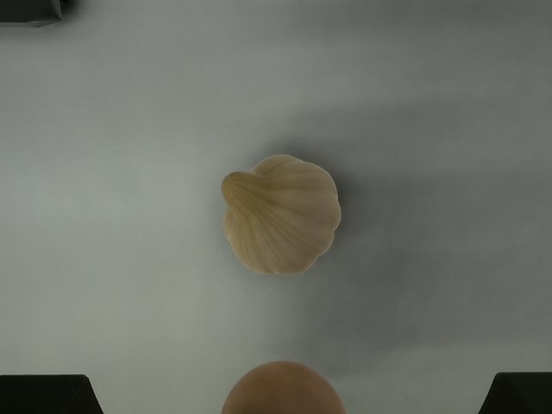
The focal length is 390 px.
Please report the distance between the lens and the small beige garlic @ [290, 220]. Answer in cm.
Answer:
Maybe 13 centimeters.
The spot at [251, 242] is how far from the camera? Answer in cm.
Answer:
13 centimeters or so.
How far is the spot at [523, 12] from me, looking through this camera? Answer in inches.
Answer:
Somewhere near 6 inches.
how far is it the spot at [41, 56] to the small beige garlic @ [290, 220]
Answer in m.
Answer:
My estimate is 0.12 meters.
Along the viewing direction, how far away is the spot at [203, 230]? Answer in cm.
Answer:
Approximately 17 centimeters.
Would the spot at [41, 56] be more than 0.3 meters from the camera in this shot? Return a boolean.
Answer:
false
